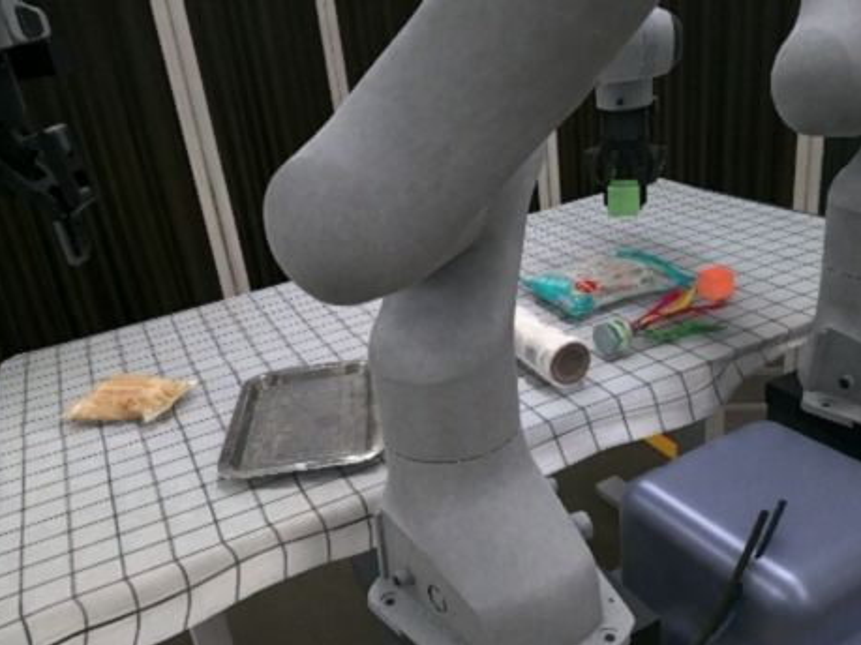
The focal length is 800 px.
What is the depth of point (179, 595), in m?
0.765
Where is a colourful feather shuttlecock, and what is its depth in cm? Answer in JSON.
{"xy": [606, 334], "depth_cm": 102.5}
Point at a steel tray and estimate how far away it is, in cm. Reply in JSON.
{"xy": [272, 402], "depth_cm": 104.2}
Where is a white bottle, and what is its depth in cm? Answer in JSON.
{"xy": [569, 364], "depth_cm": 96.8}
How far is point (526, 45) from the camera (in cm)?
41.9
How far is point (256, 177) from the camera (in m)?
1.808
